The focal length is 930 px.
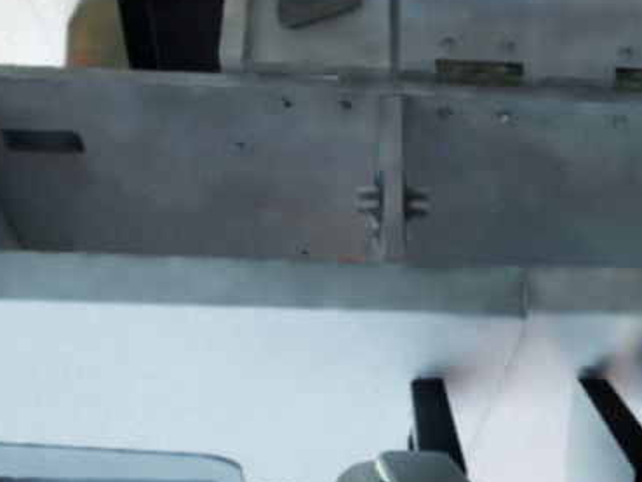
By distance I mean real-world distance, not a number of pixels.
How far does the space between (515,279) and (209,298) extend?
48 mm

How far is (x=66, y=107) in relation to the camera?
0.510 m

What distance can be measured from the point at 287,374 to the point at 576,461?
0.054m

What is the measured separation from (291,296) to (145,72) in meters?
0.373

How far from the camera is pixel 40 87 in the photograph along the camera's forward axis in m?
0.498

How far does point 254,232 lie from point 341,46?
0.160 meters

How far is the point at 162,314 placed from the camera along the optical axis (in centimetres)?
14.6

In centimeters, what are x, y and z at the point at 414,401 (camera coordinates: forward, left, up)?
(15.4, -1.6, -2.7)

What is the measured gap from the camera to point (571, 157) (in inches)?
20.85

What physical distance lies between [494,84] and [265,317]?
374 millimetres

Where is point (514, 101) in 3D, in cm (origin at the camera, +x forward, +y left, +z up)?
(49.1, -10.3, 7.4)

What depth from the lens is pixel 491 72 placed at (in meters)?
0.486

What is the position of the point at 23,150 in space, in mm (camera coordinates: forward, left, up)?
(546, 168, 50)

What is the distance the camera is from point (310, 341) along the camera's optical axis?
153mm

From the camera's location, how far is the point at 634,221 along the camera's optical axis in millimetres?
584

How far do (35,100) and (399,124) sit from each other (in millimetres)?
192

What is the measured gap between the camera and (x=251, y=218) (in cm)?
59.6

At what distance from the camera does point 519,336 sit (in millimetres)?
150
